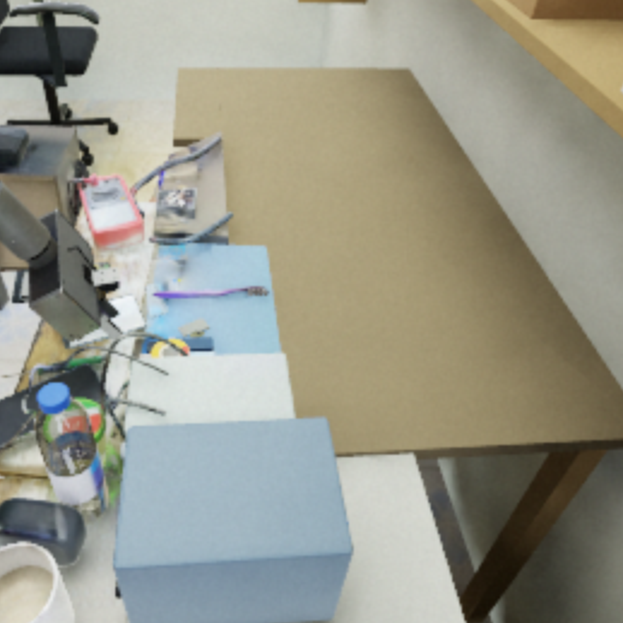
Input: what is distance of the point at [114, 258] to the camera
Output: 991 mm
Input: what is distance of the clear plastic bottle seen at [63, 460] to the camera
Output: 583 mm
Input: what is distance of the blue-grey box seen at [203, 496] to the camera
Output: 556 mm
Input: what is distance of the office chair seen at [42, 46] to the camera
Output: 2222 mm
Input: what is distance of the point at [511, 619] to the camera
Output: 1275 mm
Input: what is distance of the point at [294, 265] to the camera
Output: 1021 mm
